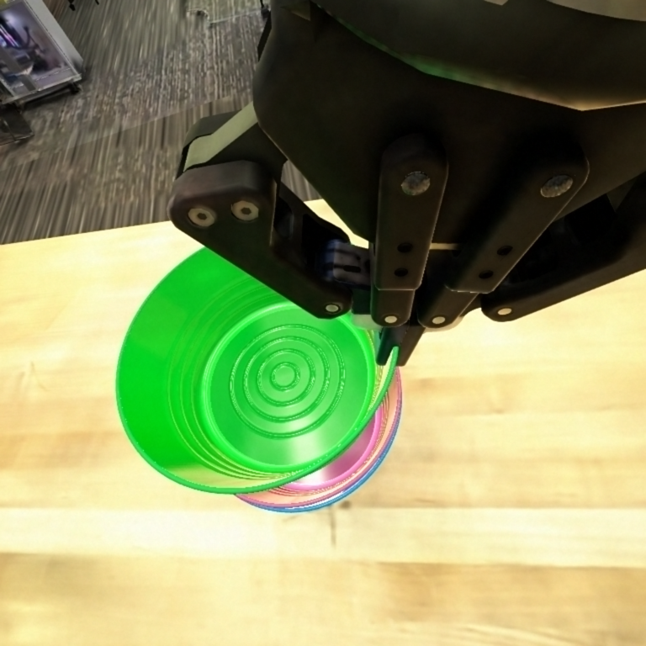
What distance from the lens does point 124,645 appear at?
22.8cm

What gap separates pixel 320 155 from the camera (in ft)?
0.248

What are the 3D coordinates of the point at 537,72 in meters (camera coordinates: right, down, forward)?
(0.020, -0.023, 0.038)

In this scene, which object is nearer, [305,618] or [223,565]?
[305,618]

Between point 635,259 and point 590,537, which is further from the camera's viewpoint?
point 590,537

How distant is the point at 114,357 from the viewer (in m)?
0.329

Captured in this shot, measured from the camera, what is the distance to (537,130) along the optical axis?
71 mm

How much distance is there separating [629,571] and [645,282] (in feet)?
0.581

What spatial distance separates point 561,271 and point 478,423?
0.162 meters

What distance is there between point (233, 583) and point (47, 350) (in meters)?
0.253

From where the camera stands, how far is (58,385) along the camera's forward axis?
32.7cm

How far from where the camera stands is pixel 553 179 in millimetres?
71

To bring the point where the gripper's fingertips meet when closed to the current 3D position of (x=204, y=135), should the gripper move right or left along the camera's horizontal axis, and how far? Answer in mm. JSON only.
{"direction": "left", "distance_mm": 54}

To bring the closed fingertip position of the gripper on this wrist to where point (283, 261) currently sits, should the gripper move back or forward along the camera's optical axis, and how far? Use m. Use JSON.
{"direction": "back", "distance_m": 0.069}

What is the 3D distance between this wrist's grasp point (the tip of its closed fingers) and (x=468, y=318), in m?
0.136

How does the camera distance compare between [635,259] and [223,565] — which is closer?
[635,259]

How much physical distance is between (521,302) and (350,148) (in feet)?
0.232

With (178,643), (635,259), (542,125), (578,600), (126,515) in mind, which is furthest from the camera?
(126,515)

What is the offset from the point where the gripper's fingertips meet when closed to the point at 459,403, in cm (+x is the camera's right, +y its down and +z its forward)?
(5.9, 4.1, 8.5)

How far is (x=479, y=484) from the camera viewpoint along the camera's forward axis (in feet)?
0.757

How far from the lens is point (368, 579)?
0.219 metres

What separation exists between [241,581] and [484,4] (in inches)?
10.63

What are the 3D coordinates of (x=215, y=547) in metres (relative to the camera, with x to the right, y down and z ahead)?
(-0.064, 0.135, 0.243)

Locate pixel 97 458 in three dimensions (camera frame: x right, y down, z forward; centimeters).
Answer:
(-16.0, 9.7, 28.8)

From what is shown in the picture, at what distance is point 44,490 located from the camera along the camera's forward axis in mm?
284

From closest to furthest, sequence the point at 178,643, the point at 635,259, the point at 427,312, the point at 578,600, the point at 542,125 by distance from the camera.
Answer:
the point at 542,125 → the point at 635,259 → the point at 427,312 → the point at 578,600 → the point at 178,643
